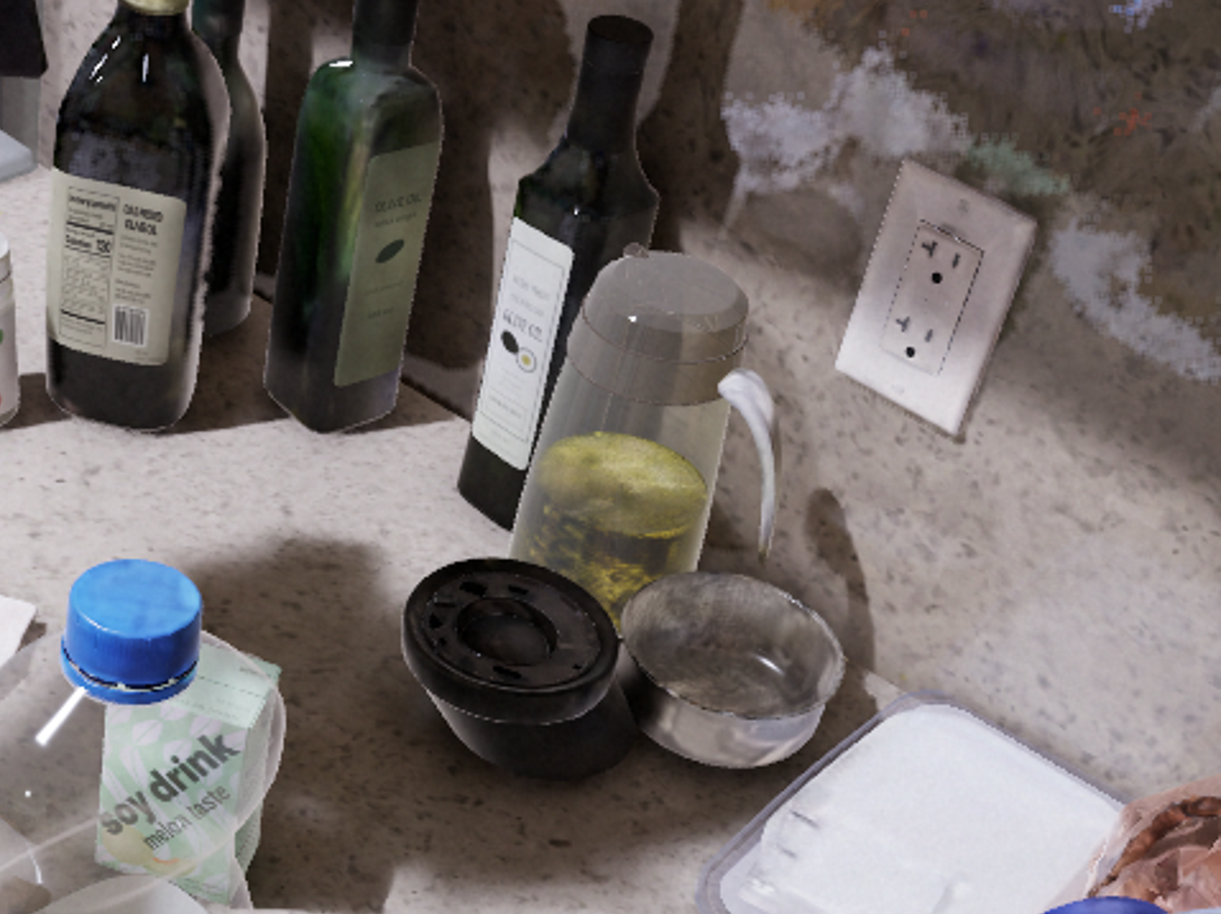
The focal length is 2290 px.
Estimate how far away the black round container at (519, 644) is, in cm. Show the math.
True size: about 11.2 cm
Edge pixels: (493, 557), (537, 778)
Apparent size = sqrt((537 - 493)^2 + (778 - 557)^2) = 225 px
Distance from the camera = focal length * true size / apparent size = 2290 * 11.2 / 225 = 114.0 cm
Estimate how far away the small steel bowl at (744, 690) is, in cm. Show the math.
True size: about 10.7 cm
Edge pixels: (621, 617), (819, 716)
Apparent size = sqrt((819 - 621)^2 + (716 - 617)^2) = 221 px
Distance from the camera = focal length * true size / apparent size = 2290 * 10.7 / 221 = 110.9 cm
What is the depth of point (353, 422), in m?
1.26
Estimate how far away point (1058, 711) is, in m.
1.12
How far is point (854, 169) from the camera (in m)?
1.06
